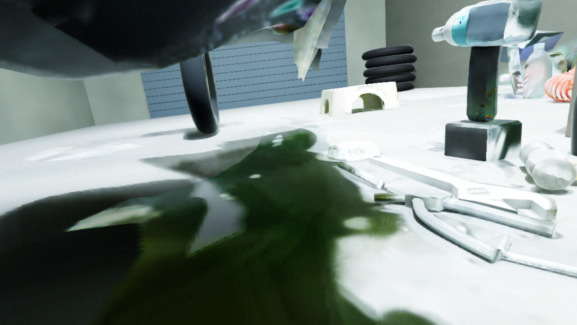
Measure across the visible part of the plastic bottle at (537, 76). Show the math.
Real span ≈ 21.4 cm
Edge pixels: (536, 98), (540, 43)
Span in pixels = √((540 - 536)² + (98 - 43)²) = 55 px
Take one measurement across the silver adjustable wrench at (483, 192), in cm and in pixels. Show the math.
Real span ≈ 23.5 cm
Edge pixels: (389, 170), (557, 210)
Span in pixels = √((557 - 389)² + (210 - 170)²) = 173 px
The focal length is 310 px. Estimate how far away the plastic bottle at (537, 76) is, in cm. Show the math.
Depth = focal length · real span / span in pixels = 310 · 21.4 / 55 = 120.6 cm
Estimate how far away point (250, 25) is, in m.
0.243
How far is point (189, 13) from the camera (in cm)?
19.0
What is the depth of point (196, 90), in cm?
114.6
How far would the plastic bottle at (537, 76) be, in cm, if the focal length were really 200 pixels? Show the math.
Depth = focal length · real span / span in pixels = 200 · 21.4 / 55 = 77.8 cm
